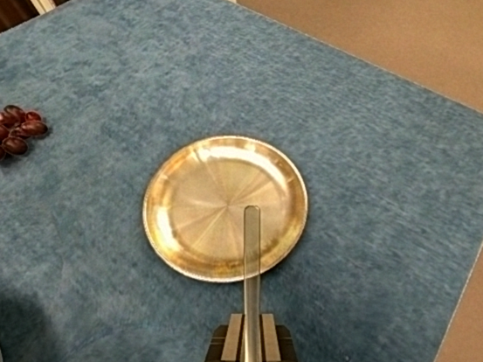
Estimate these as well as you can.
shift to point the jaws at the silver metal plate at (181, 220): 6.3 cm left; 4.2 cm up
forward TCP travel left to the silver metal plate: 11.0 cm
